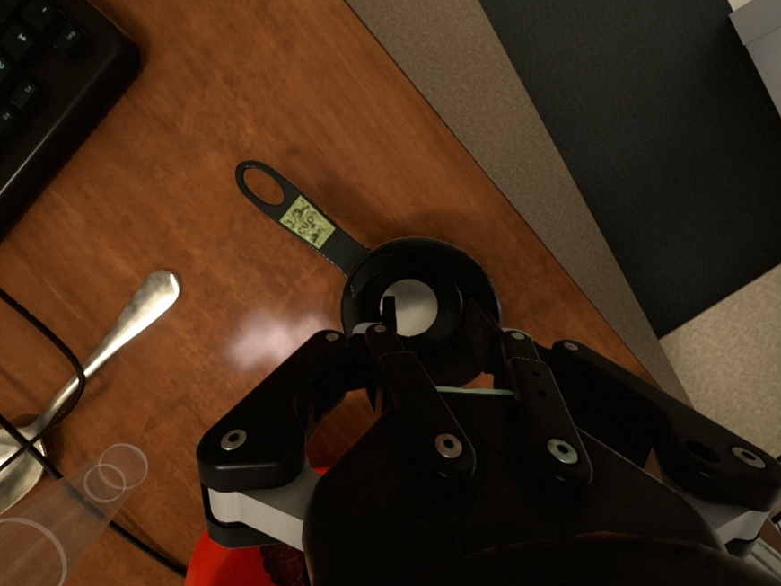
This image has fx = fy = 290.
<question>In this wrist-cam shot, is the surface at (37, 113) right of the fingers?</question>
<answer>no</answer>
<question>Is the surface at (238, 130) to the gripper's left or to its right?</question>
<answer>left</answer>
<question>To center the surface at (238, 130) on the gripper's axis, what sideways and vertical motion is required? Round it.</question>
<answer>12cm to the left / 10cm up</answer>
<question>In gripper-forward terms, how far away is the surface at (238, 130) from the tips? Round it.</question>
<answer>5cm</answer>
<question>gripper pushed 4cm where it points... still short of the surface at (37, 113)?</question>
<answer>no</answer>
